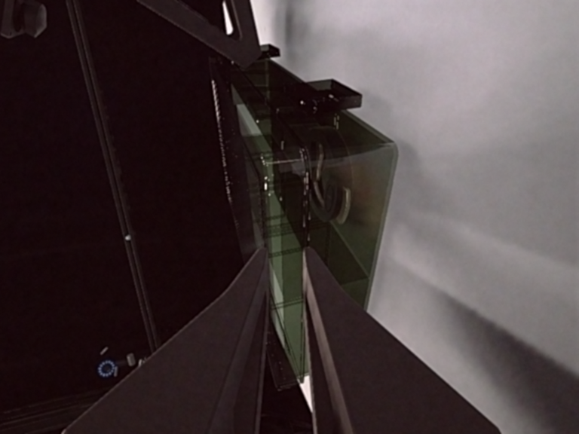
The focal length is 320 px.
Query: I want to know how far point x=150, y=110 is from the camera. (Unit: m)
Result: Looks like 1.18 meters.
Query: I need to know which of point x=194, y=243 and point x=201, y=27 is farther from the camera.
Result: Point x=194, y=243, by depth.
Query: Does point x=28, y=279 lie beyond 0.8 meters of the camera? Yes or no?
Result: yes
Query: For the log: distance between point x=88, y=192 and point x=72, y=275, in m?
Result: Roughly 0.35 meters in a straight line.
Query: From this vantage point, how far off is point x=88, y=192, in m?
Result: 1.22 meters.
Query: How far does point x=72, y=275 lie from the point of view of this shot, in m?
Result: The depth is 1.28 meters.
